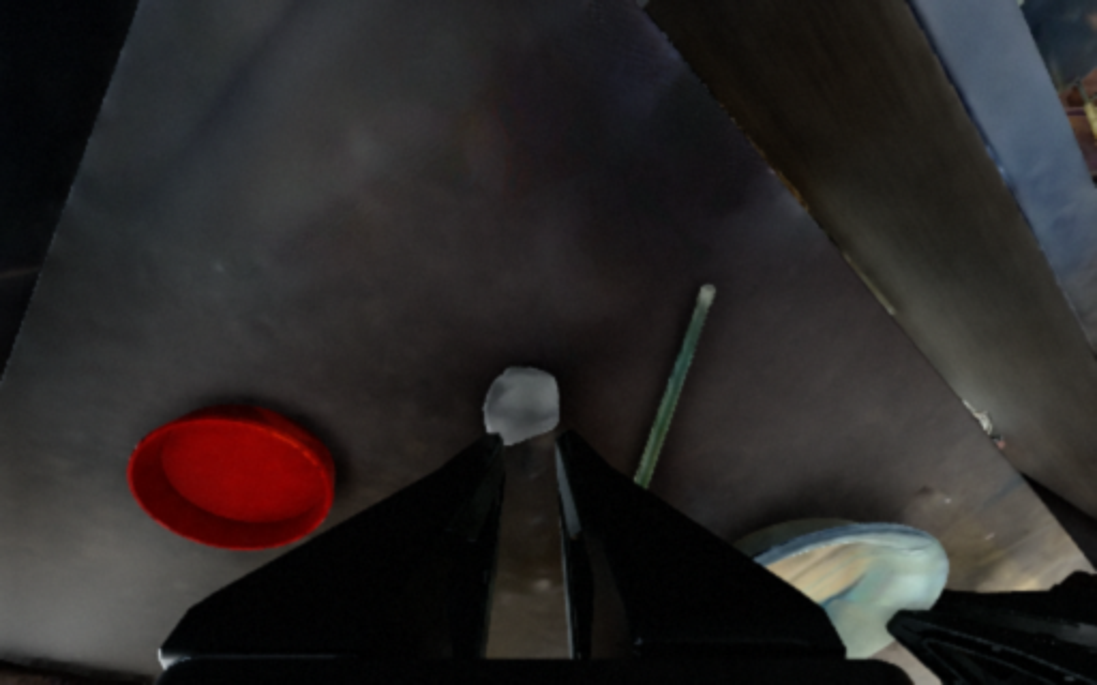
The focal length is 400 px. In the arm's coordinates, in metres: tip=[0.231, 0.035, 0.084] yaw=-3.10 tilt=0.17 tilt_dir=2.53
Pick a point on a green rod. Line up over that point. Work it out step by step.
Green rod: pixel (673, 384)
Spot straight below the gripper: (530, 432)
Offset right in the image ≈ 0.047 m
Offset up in the image ≈ 0.014 m
Image right, in the arm's axes = (cos(yaw), sin(yaw)) = (cos(-3.10), sin(-3.10)) = (-0.999, -0.042)
Image up, in the arm's axes = (-sin(yaw), cos(yaw)) = (0.042, -0.999)
Move = offset right × image right + offset up × image up = 0.047 × (-0.999, -0.042) + 0.014 × (0.042, -0.999) = (-0.046, -0.016) m
Target = tip + move = (0.231, 0.035) + (-0.046, -0.016) = (0.185, 0.019) m
Length of the move = √((-0.046)² + (-0.016)²) = 0.049 m
Lined up to begin with (within 0.02 m)? 0.049 ≥ 0.02, so no
